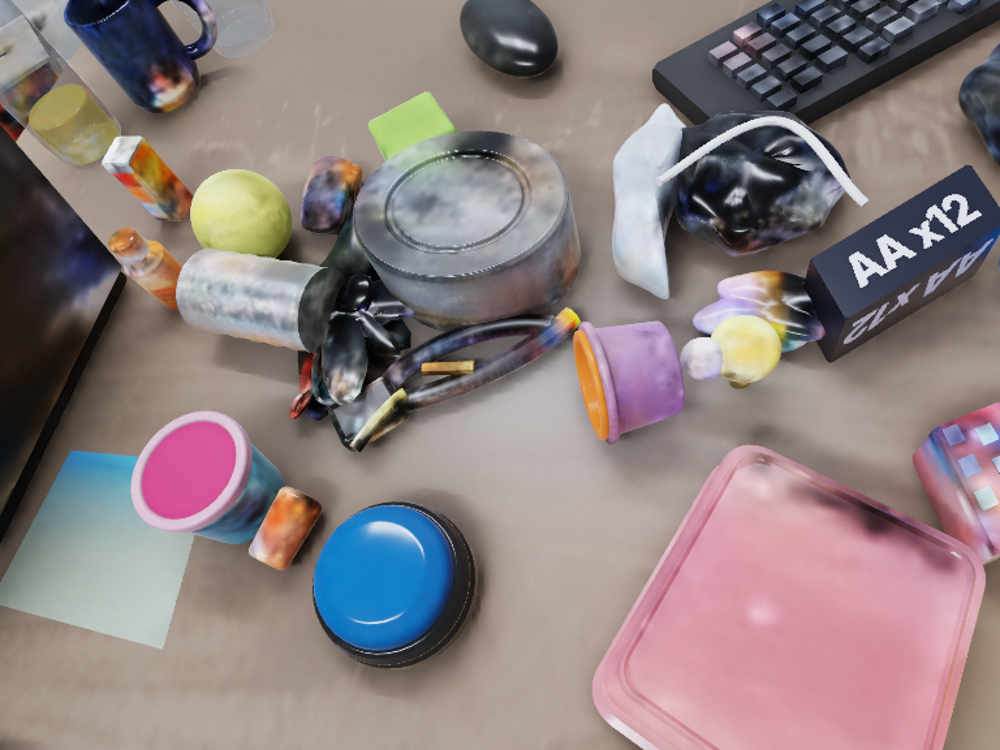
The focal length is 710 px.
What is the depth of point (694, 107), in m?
0.484
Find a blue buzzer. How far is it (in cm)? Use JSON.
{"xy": [400, 574], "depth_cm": 34.8}
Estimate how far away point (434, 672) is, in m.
0.366
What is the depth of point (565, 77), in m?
0.550
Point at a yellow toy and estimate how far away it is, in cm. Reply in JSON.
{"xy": [753, 344], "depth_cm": 36.2}
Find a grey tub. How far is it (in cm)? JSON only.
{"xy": [460, 218], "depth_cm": 42.2}
